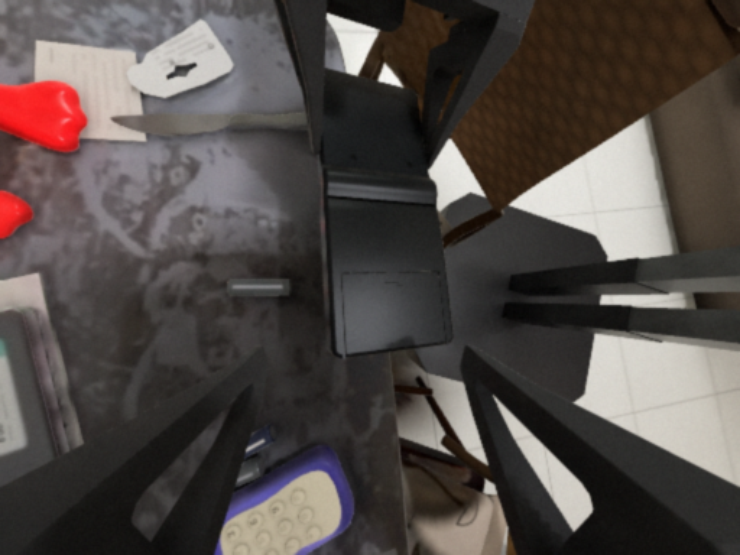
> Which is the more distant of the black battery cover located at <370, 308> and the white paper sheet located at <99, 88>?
white paper sheet
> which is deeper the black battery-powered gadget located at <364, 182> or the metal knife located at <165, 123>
metal knife
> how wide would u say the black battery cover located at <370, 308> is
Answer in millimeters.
43
